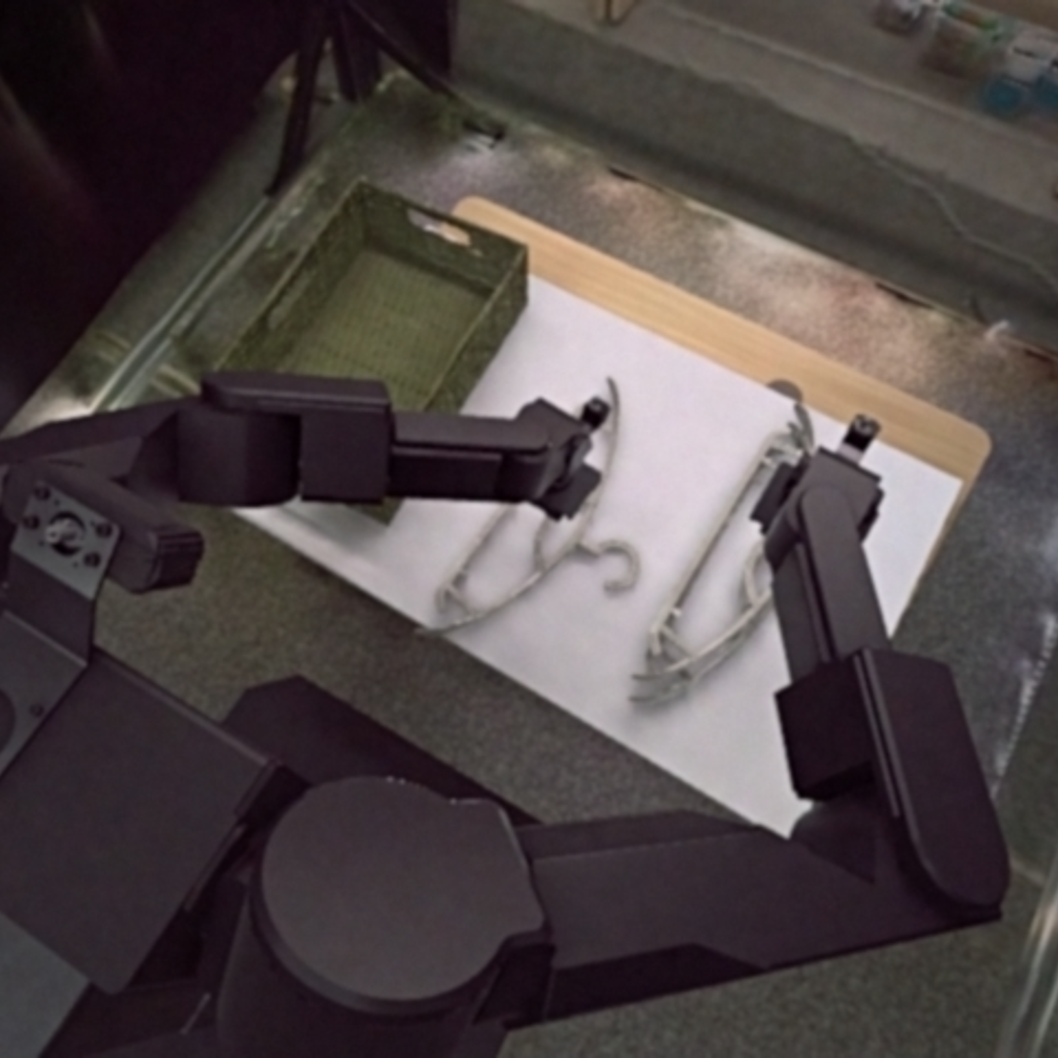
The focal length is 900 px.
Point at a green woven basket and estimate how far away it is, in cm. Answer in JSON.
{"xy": [404, 285], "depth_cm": 127.3}
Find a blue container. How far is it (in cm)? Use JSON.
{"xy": [1048, 93], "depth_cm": 220.8}
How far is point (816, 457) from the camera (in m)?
0.750
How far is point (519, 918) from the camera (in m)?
0.404
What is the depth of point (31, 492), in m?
0.419
